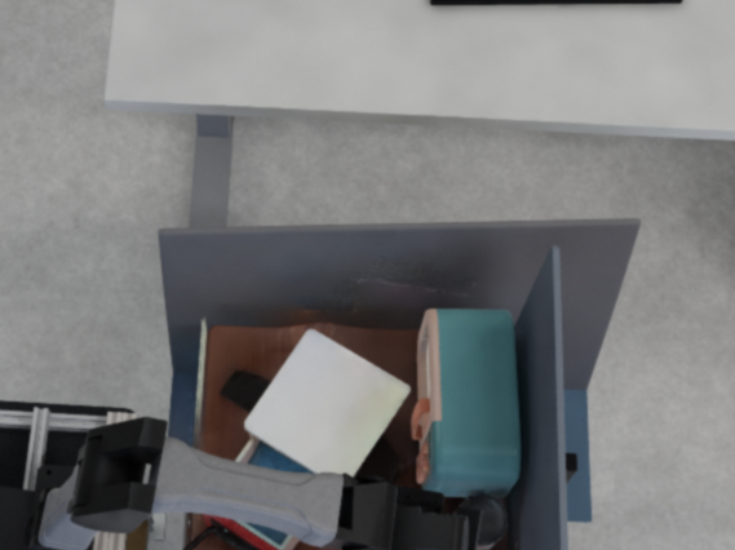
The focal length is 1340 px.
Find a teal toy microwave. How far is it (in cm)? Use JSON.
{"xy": [470, 387], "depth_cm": 160.1}
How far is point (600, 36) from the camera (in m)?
1.883
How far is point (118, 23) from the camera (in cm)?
186.3
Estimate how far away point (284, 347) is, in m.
1.771
